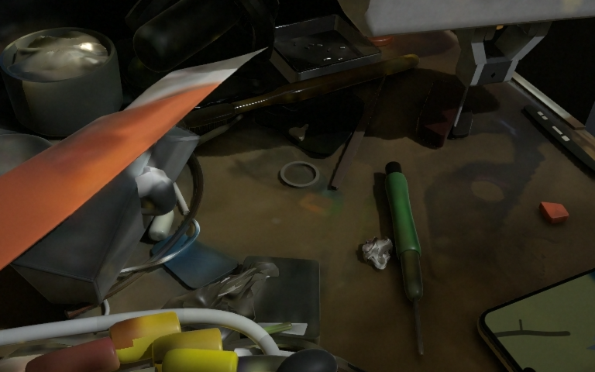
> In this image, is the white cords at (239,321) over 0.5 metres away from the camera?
No.
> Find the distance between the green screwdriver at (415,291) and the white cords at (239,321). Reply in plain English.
It comes to 0.097 metres.
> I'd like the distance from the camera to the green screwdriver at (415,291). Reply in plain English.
0.320 metres from the camera.
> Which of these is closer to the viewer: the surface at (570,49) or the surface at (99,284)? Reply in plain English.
The surface at (99,284) is in front.
